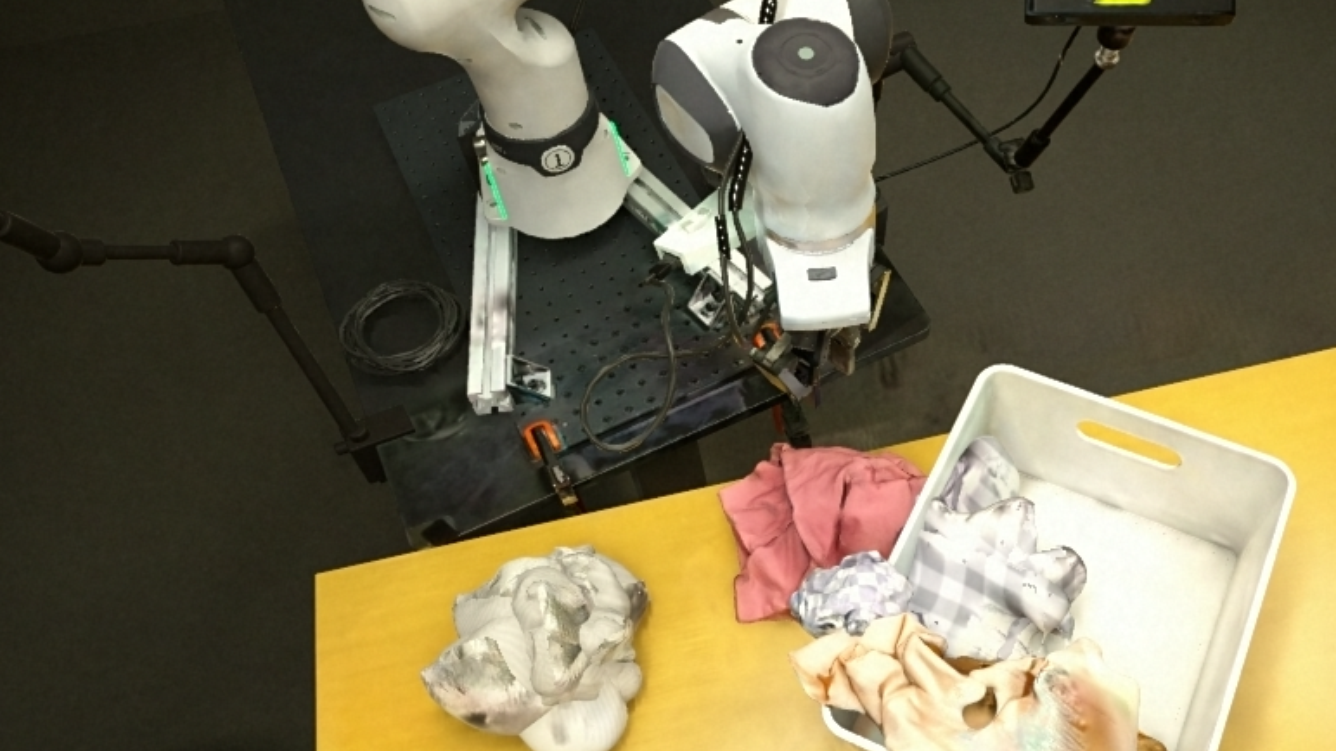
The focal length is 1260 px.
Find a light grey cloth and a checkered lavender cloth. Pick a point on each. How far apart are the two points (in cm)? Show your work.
Light grey cloth: pixel (561, 694), depth ≈ 107.9 cm
Checkered lavender cloth: pixel (985, 545), depth ≈ 111.2 cm
Difference in the image plane ≈ 38.8 cm
Depth difference = 111.2 - 107.9 = 3.3 cm
Straight-line distance = sqrt(difference in the image plane^2 + depth difference^2) = sqrt(38.8^2 + 3.3^2) = 38.9 cm
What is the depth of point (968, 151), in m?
2.565
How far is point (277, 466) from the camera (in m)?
2.208
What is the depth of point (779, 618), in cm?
120.7
